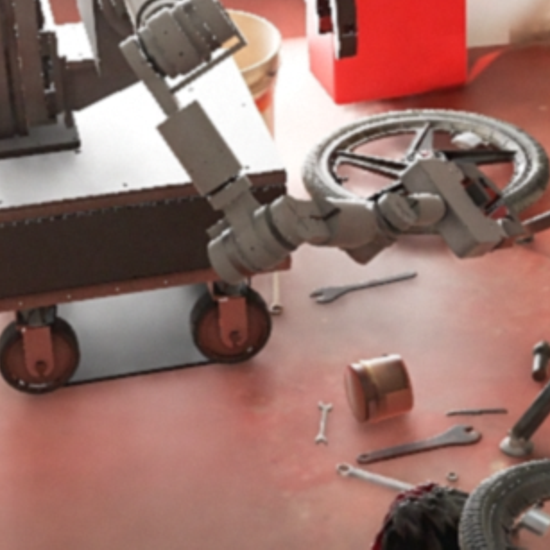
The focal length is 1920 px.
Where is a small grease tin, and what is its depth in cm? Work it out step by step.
Pixel: (364, 382)
Opposite edges: (374, 360), (383, 419)
Span in the image = √((383 - 374)² + (419 - 360)²) = 60 px
Physical span ≈ 9.4 cm
Depth = focal length × physical span / span in the image = 1920 × 9.4 / 60 = 300.8 cm
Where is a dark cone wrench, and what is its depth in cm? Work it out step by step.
Pixel: (427, 445)
Opposite edges: (360, 454), (480, 432)
Span in the image = √((480 - 360)² + (454 - 432)²) = 122 px
Physical span ≈ 19.8 cm
Depth = focal length × physical span / span in the image = 1920 × 19.8 / 122 = 311.6 cm
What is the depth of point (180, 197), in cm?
306.4
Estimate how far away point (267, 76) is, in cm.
368.8
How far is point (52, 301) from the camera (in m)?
3.079
